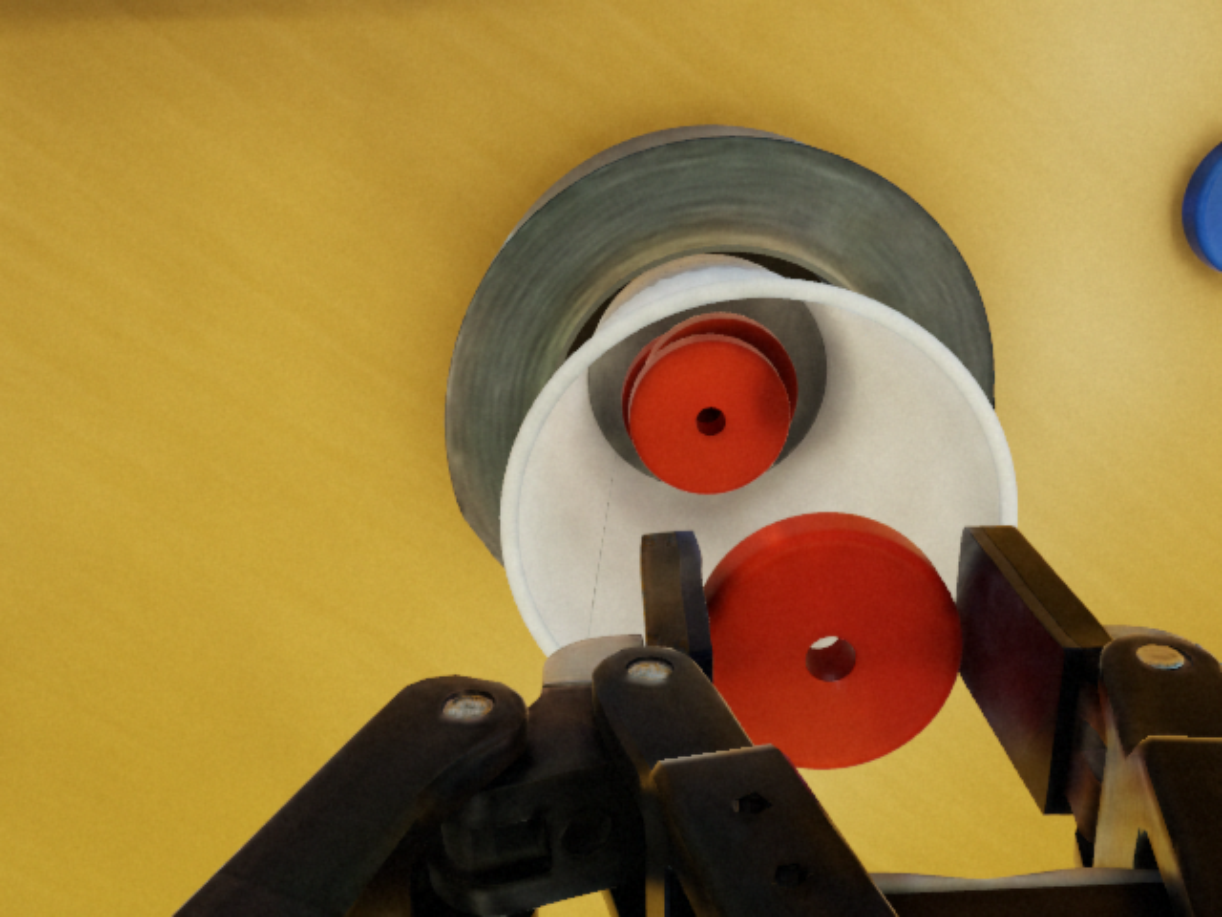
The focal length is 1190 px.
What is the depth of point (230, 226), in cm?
29.6
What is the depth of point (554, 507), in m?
0.24
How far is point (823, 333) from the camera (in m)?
0.29
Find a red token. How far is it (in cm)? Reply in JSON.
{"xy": [728, 369], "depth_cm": 26.9}
